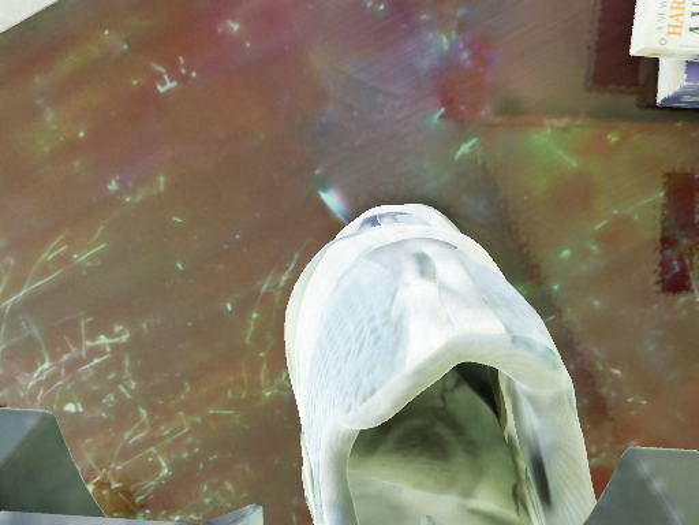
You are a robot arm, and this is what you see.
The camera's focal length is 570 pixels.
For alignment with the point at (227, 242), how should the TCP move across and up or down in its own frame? 0.082 m left / 0.013 m down.
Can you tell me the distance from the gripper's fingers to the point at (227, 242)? 0.228 m.
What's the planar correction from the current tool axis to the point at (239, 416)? 0.073 m left / 0.112 m down.
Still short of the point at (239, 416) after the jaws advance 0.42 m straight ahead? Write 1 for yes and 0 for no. 0
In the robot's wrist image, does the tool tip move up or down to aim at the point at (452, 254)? Up.
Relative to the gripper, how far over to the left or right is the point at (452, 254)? 0.029 m right.
